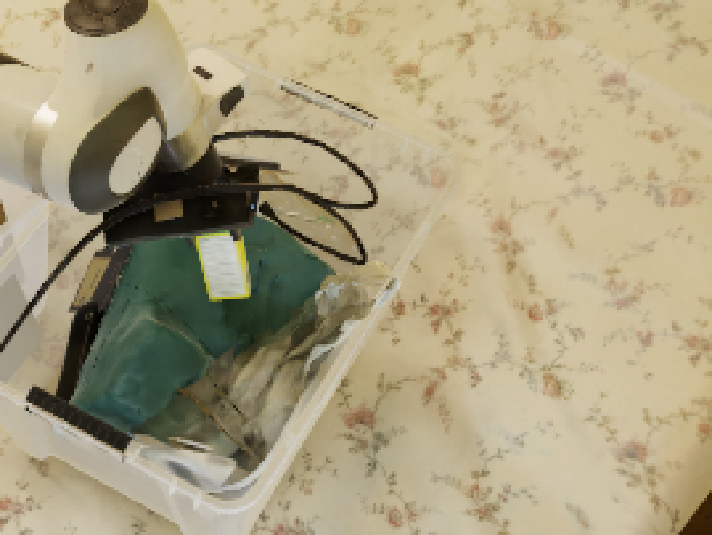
Query: distance camera point [546, 435]
Result: 1.40 m
Query: distance camera point [485, 83]
Result: 1.71 m
Query: distance camera the yellow box at [223, 258]
Result: 1.17 m
